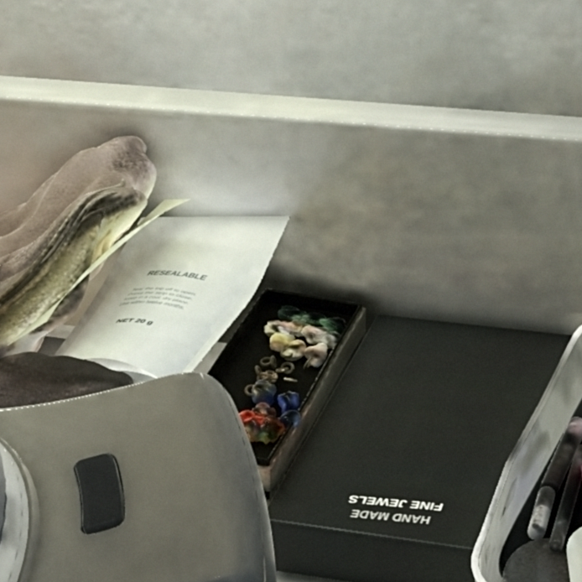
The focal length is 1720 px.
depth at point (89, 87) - 0.949 metres
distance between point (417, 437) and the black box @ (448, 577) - 0.084 metres
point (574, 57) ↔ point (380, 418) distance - 0.207 metres
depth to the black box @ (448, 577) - 0.805 metres
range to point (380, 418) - 0.878 metres
